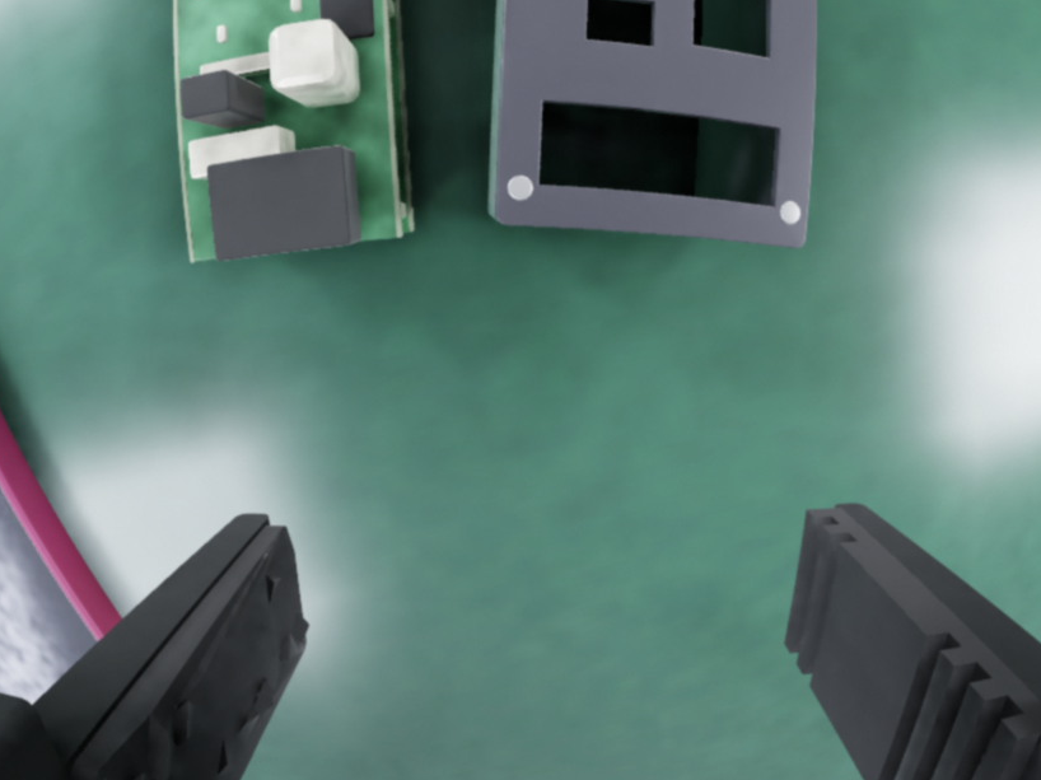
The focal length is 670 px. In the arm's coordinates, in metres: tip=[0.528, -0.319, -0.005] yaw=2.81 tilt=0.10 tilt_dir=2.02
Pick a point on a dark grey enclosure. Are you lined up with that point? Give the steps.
Dark grey enclosure: pixel (761, 94)
Spot straight below the gripper: (516, 397)
Error right in the image ≈ 0.029 m
Error up in the image ≈ 0.051 m
Image right, in the arm's axes = (cos(yaw), sin(yaw)) = (cos(2.81), sin(2.81)) = (-0.946, 0.326)
Image up, in the arm's axes = (-sin(yaw), cos(yaw)) = (-0.326, -0.946)
Move = error right × image right + error up × image up = 0.029 × (-0.946, 0.326) + 0.051 × (-0.326, -0.946) = (-0.044, -0.039) m
New position = tip + move = (0.528, -0.319) + (-0.044, -0.039) = (0.484, -0.358) m
Distance to move = √((-0.044)² + (-0.039)²) = 0.059 m
Lined up (within 0.02 m)? 0.059 ≥ 0.02, so no
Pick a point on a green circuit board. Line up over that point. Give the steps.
Green circuit board: pixel (279, 166)
Spot straight below the gripper: (516, 397)
Error right in the image ≈ -0.033 m
Error up in the image ≈ 0.044 m
Image right, in the arm's axes = (cos(yaw), sin(yaw)) = (cos(2.81), sin(2.81)) = (-0.946, 0.326)
Image up, in the arm's axes = (-sin(yaw), cos(yaw)) = (-0.326, -0.946)
Move = error right × image right + error up × image up = -0.033 × (-0.946, 0.326) + 0.044 × (-0.326, -0.946) = (0.017, -0.052) m
New position = tip + move = (0.528, -0.319) + (0.017, -0.052) = (0.545, -0.371) m
Distance to move = √(0.017² + (-0.052)²) = 0.055 m
Lined up to begin with (within 0.02 m)? 0.055 ≥ 0.02, so no
